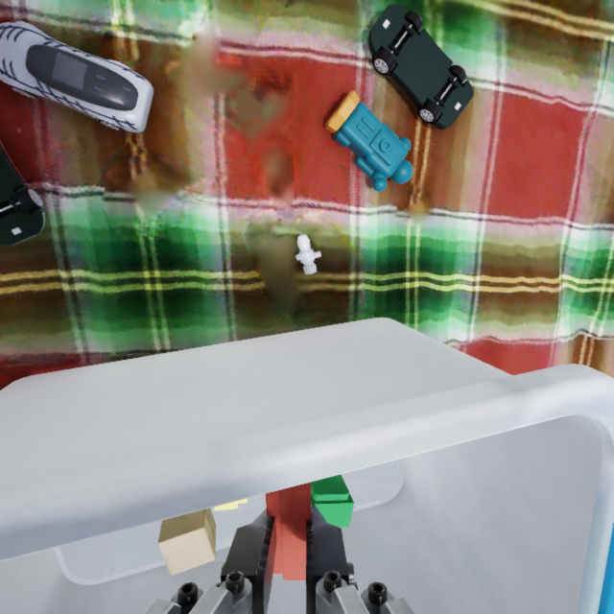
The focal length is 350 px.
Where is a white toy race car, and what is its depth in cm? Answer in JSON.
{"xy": [103, 87], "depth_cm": 15.0}
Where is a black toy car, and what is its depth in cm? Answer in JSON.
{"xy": [435, 84], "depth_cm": 18.5}
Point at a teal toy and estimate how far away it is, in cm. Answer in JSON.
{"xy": [377, 143], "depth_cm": 18.4}
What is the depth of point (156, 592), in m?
0.214
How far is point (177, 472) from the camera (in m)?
0.078
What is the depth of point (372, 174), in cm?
19.5
